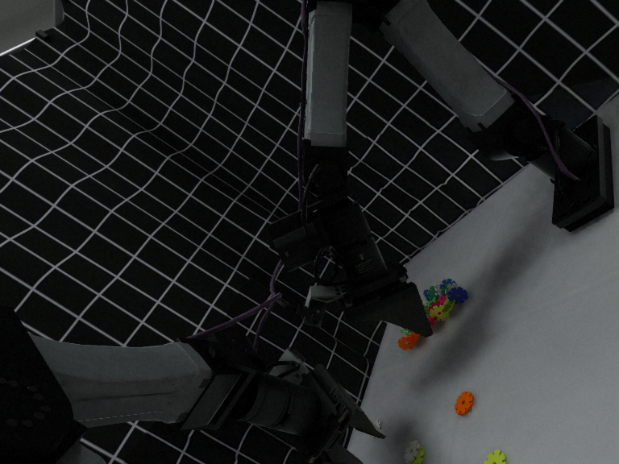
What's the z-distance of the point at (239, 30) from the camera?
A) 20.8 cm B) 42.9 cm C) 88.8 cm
C
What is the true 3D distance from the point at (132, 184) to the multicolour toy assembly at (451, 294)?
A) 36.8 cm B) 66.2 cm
B
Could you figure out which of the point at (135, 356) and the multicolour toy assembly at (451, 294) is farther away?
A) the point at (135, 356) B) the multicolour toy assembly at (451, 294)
B
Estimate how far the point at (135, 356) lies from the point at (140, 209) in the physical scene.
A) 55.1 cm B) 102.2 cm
A
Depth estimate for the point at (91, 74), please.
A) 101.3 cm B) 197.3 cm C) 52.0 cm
A
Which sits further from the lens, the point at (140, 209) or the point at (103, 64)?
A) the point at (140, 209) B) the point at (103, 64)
B
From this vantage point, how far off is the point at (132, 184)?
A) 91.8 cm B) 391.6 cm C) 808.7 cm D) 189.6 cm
A
